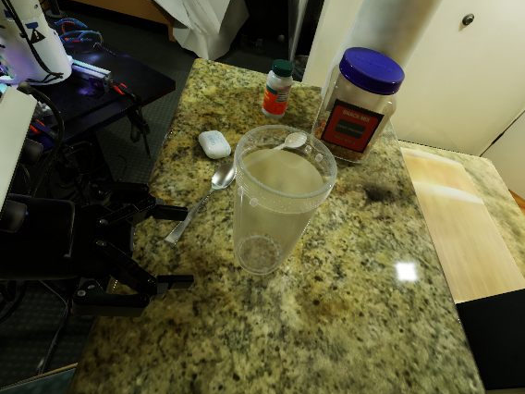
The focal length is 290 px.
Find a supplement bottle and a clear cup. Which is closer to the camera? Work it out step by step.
Supplement bottle: at (274, 95), depth ≈ 58.3 cm
Clear cup: at (262, 204), depth ≈ 26.1 cm
Compare the depths: 26.1 < 58.3
Answer: clear cup
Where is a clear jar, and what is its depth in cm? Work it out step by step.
Location: (340, 125)
Opposite edges: (321, 102), (381, 133)
Size in the image = √((381 − 321)² + (133 − 102)²) = 68 px
Real size ≈ 12.5 cm
Distance = focal length × real size / size in the image = 290 × 12.5 / 68 = 53.3 cm
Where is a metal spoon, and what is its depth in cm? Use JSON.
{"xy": [225, 178], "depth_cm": 48.9}
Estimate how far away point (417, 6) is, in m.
0.486
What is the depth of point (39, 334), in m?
1.096
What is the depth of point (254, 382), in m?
0.329
